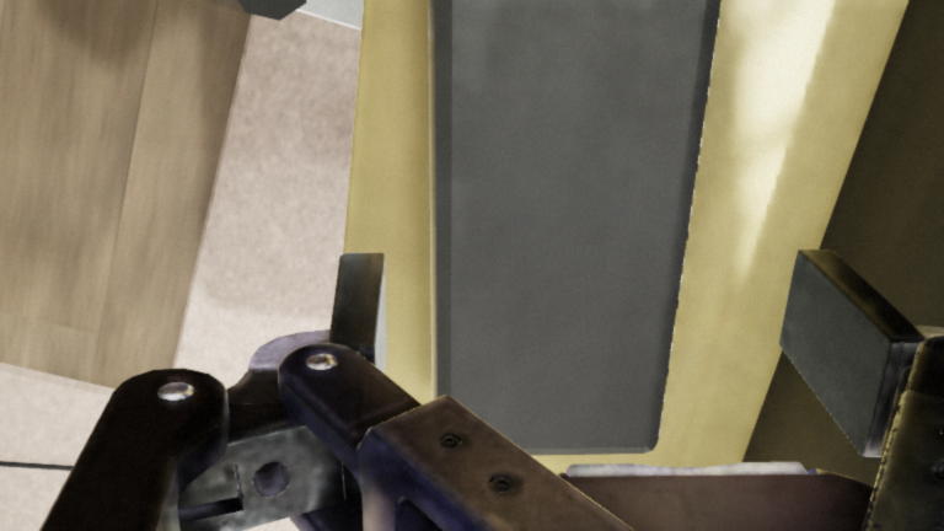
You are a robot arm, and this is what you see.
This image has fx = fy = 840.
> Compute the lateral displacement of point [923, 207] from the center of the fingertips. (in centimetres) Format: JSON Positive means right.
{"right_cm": 8.7}
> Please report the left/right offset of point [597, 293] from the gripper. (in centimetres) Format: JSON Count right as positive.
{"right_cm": 1.2}
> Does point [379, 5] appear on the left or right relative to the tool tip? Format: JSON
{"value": "left"}
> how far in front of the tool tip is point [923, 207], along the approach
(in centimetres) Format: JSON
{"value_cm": 2.5}
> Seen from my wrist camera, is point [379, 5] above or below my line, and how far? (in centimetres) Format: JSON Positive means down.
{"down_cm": -4.8}
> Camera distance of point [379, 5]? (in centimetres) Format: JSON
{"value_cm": 21.1}
